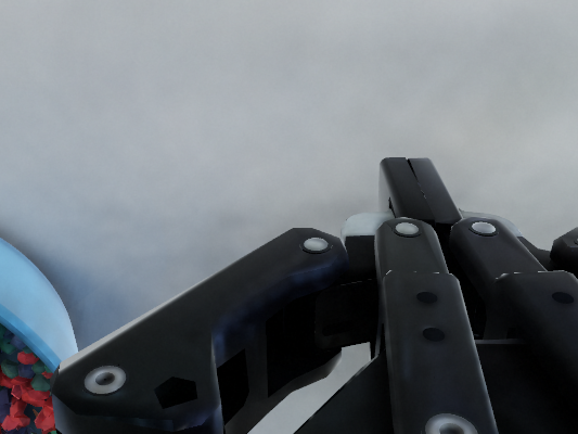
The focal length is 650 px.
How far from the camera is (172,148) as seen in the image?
231 millimetres

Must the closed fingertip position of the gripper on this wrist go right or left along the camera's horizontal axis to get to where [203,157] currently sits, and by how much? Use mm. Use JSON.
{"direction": "left", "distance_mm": 60}

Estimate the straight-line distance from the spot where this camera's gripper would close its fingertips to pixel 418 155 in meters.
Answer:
0.066

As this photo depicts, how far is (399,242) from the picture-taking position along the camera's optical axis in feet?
0.396

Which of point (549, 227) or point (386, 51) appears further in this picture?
point (549, 227)

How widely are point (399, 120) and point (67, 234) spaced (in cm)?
13.1

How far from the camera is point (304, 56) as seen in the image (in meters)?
0.216

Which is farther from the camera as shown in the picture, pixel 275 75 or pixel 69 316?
pixel 69 316

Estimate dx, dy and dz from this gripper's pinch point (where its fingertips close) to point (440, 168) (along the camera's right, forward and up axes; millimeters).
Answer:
(26, 65, 11)

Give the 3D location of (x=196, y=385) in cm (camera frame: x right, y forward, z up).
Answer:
(-1.2, 8.6, -2.2)

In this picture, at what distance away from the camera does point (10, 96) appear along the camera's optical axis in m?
0.221

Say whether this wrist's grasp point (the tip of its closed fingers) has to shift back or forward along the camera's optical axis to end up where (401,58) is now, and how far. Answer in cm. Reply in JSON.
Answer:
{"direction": "forward", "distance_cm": 4.5}

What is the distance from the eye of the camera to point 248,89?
0.221 metres

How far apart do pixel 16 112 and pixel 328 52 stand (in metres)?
0.109

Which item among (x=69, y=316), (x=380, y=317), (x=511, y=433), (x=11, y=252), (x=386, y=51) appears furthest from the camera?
(x=69, y=316)

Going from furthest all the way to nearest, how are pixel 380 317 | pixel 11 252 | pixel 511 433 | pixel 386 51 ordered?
pixel 11 252 → pixel 386 51 → pixel 380 317 → pixel 511 433

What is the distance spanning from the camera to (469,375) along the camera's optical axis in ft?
0.268

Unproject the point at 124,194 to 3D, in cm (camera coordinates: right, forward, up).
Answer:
(-6.1, 23.9, 0.8)

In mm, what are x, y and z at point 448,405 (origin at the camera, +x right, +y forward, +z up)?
(19, 77, -22)

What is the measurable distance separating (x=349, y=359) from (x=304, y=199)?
7.9 centimetres

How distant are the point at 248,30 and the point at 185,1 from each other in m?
0.022

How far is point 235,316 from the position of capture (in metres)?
0.101

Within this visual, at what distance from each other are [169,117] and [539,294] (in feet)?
0.515

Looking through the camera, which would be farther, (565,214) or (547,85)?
(565,214)

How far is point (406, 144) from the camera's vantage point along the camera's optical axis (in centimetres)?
23.1

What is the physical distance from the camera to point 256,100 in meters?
0.223

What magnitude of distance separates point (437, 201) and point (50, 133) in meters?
0.147
